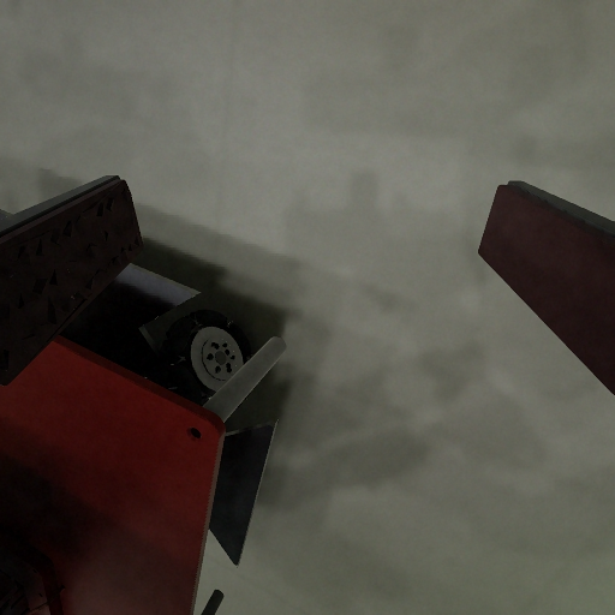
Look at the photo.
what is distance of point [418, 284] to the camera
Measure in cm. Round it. Its depth is about 41 cm.
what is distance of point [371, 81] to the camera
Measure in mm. Around 349 mm.
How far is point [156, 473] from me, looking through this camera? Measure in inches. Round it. Maybe 11 in.
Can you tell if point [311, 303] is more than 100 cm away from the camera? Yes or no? No
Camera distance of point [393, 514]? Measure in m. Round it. About 0.55 m.
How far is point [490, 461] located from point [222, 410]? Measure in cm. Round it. Estimated: 39 cm.
